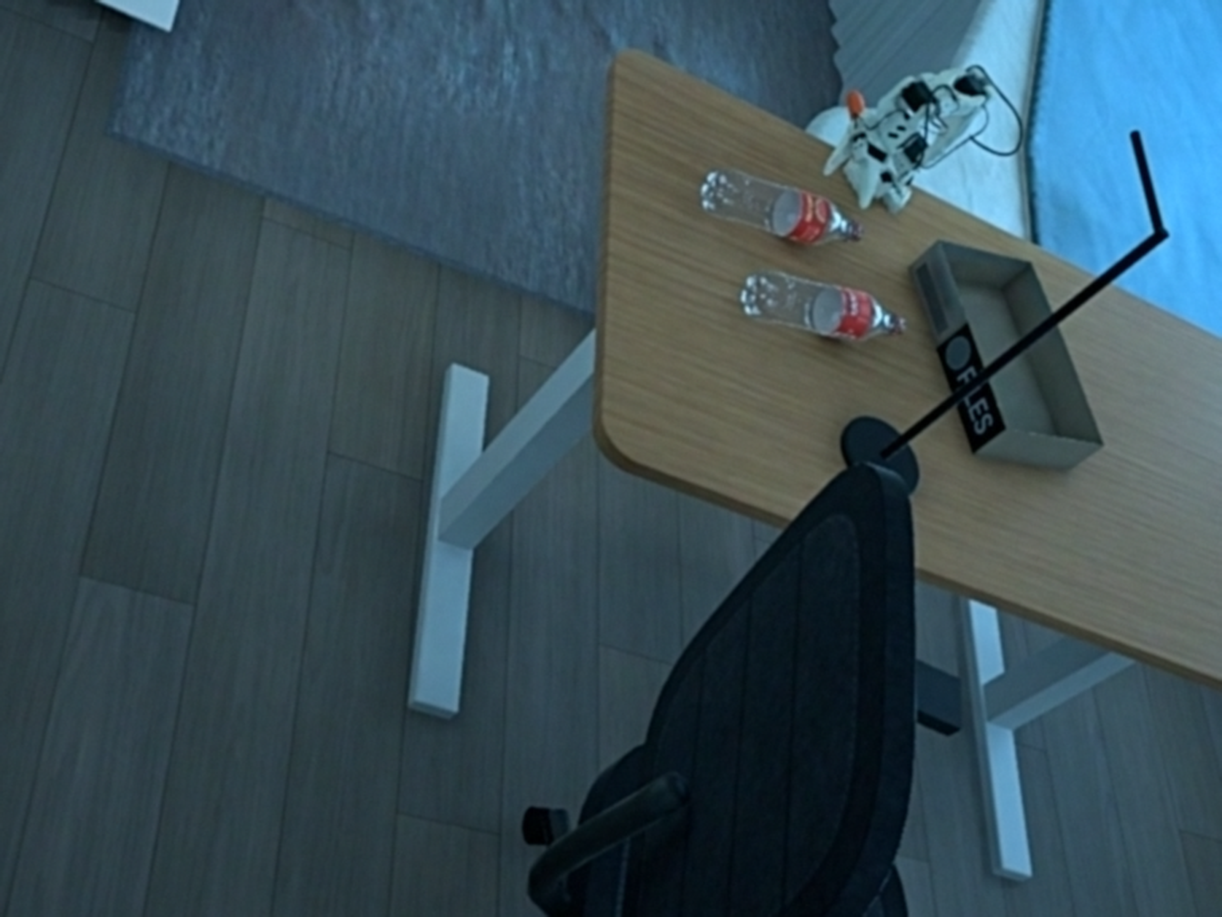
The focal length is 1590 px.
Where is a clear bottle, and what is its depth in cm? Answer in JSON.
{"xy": [794, 222], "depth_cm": 208.9}
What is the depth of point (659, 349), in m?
1.893
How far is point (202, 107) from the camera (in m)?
2.729
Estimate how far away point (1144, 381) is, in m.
2.436
